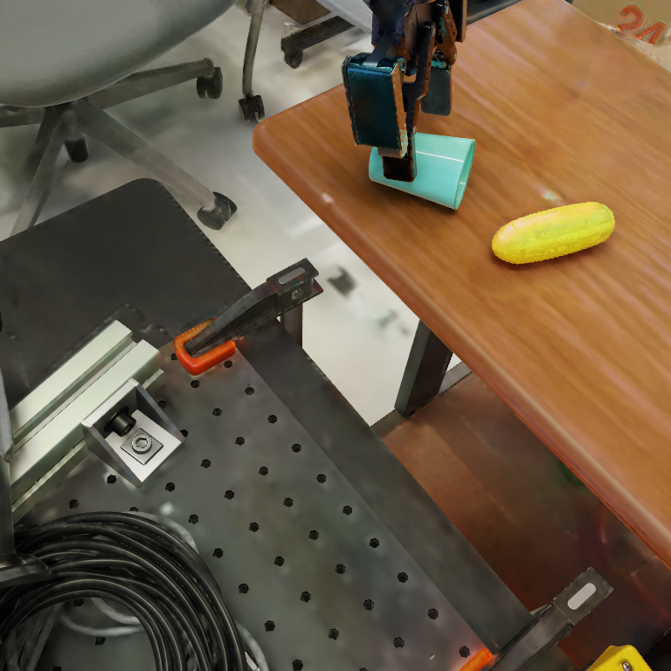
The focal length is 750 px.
[request] Checking: how far is the clamp located at <237, 321> from my camera right now?
[reply] around 0.494 m
[request] So how far away from us is the point at <236, 110> in this picture?
[reply] around 1.710 m
[request] Quick one: depth of the coiled black cable located at <147, 577>?
[reply] around 0.400 m
[request] how far away is the yellow corn located at <527, 242> from the camera in this shot
[reply] around 0.496 m
